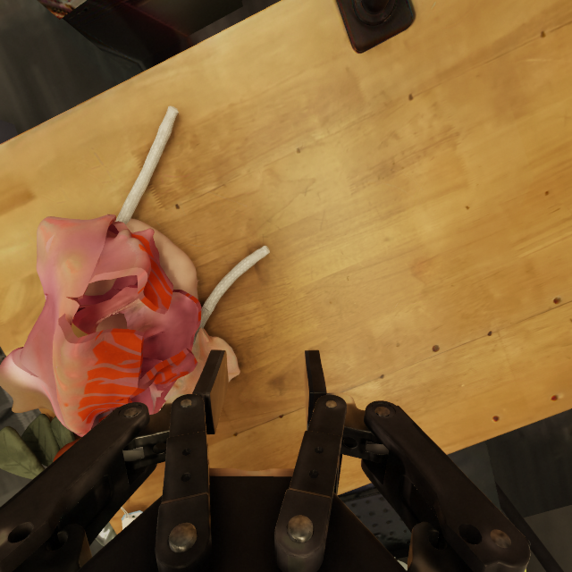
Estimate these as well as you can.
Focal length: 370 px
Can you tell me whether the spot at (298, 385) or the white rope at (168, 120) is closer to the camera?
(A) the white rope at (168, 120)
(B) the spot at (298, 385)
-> (A)
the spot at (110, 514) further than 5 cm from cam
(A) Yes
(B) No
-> (A)
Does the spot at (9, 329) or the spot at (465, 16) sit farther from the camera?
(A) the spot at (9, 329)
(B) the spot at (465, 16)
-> (A)
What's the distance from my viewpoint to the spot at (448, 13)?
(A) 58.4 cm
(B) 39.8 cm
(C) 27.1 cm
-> (B)
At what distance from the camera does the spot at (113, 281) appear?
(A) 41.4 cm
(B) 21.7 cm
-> (A)
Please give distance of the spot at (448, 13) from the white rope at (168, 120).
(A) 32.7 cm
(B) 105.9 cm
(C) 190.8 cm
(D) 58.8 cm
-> (A)
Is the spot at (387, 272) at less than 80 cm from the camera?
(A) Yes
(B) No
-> (A)
